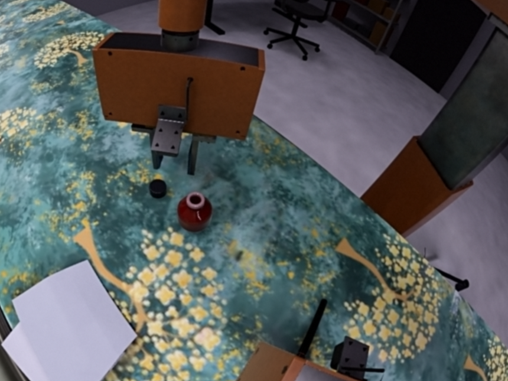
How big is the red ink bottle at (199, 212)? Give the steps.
Physical size ≈ 4.5 cm
Edges: (177, 212), (212, 212)
Size in the image = 212 − 177 = 35 px
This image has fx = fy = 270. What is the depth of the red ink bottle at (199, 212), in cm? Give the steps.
Depth = focal length × physical size / size in the image = 270 × 4.5 / 35 = 34.7 cm
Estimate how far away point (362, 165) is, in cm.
165.2
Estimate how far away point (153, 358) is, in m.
0.256
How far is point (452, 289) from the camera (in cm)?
34.4
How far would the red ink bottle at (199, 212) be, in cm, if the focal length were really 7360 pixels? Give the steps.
Depth = focal length × physical size / size in the image = 7360 × 4.5 / 35 = 946.3 cm
